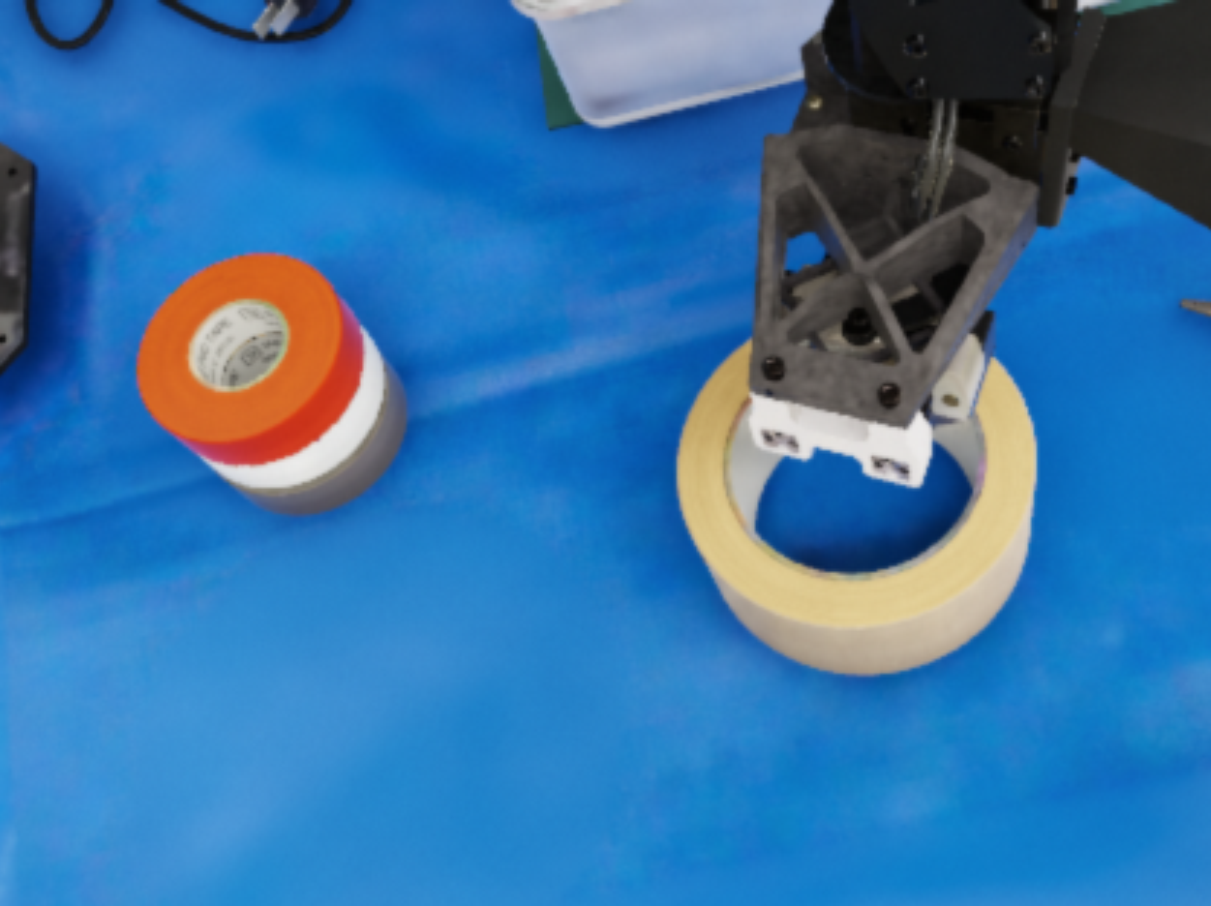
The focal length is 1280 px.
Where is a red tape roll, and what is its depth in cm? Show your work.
Location: (257, 428)
Edges: (174, 437), (330, 281)
Apparent size = √((330 − 174)² + (437 − 281)²) = 221 px
Physical size ≈ 7.4 cm
Depth = focal length × physical size ÷ apparent size = 1280 × 7.4 ÷ 221 = 42.9 cm
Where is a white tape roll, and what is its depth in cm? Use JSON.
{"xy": [361, 410], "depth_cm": 45.0}
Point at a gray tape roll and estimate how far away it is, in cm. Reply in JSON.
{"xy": [347, 477], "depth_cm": 45.9}
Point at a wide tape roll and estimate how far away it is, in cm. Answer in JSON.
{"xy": [939, 593], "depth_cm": 37.4}
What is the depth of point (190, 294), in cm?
44.6
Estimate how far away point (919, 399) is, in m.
0.30
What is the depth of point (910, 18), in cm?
24.9
